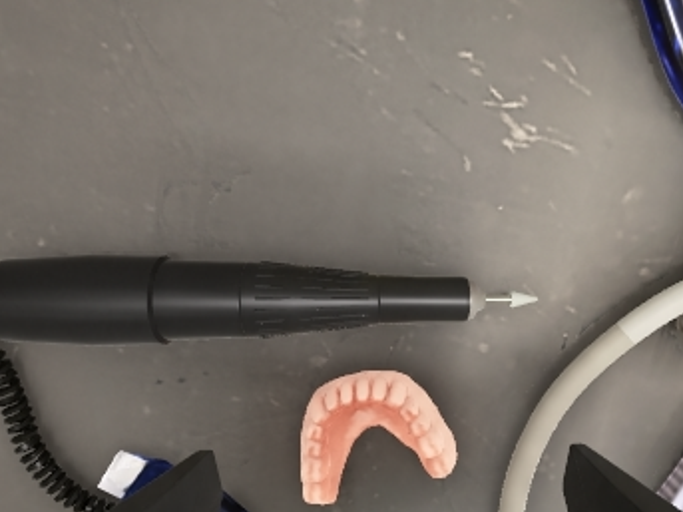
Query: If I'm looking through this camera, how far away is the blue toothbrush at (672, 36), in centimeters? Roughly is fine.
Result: 14 cm
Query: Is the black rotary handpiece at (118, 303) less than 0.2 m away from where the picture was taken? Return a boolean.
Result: true
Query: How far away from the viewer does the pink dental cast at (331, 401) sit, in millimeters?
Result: 162 mm
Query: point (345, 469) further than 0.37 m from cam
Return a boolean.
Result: false
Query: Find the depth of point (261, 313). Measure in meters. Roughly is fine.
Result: 0.15 m
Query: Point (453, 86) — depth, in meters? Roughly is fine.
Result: 0.16 m
